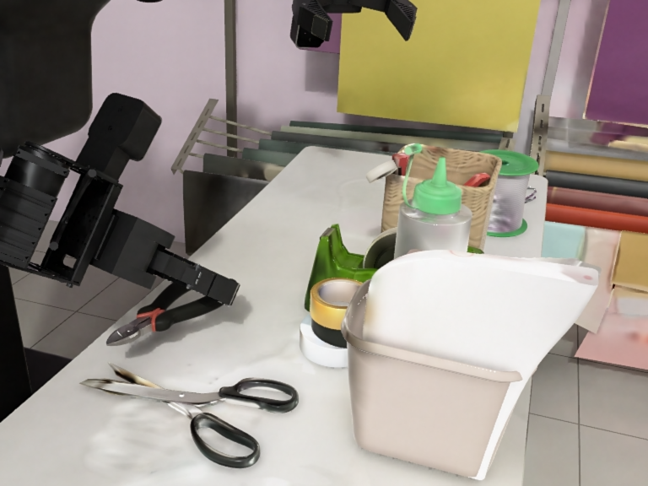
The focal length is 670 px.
[request] Depth estimate for the white roll located at (317, 349), please. Give it in centimeters. Tell me briefly.
[reply] The white roll located at (317, 349) lies at roughly 70.4 cm from the camera.
[request] Where along the depth axis is point (460, 8), counting from the camera? Give it in centimeters. Tell me briefly.
[reply] In this image, the depth of point (460, 8) is roughly 153.4 cm.
[request] Let me know whether the black handled scissors located at (149, 388) is farther from the camera than 130 cm. Answer yes or no.
[reply] No
